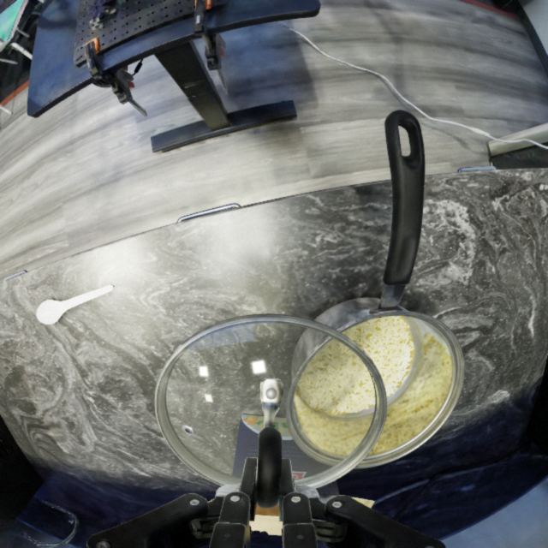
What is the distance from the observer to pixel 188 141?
1.029 m

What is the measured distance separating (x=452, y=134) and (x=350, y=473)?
1.444 meters

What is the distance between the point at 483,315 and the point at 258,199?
3.175ft

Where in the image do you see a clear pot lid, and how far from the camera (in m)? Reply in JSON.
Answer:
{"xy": [309, 420], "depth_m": 0.156}

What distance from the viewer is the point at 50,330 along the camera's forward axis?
1.034 feet

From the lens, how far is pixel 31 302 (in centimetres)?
30.8

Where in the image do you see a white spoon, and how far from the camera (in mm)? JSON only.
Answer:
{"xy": [49, 315], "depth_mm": 307}

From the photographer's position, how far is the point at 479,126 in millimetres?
1047

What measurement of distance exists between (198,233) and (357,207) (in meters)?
0.174

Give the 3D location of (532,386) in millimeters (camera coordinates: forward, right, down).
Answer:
(334, 482, 210)

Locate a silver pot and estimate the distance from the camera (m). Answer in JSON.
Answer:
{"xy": [431, 400], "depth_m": 0.252}

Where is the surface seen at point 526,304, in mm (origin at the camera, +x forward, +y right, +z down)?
(306, 388, 47)

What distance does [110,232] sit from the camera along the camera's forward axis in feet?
3.782

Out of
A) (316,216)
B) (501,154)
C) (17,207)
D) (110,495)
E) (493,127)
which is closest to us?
(316,216)

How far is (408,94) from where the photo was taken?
1036mm

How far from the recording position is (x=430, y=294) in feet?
0.995

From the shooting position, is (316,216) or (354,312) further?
(316,216)

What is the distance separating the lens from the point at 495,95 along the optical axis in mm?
1005

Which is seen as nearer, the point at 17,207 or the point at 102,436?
the point at 102,436

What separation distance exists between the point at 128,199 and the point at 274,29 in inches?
42.23
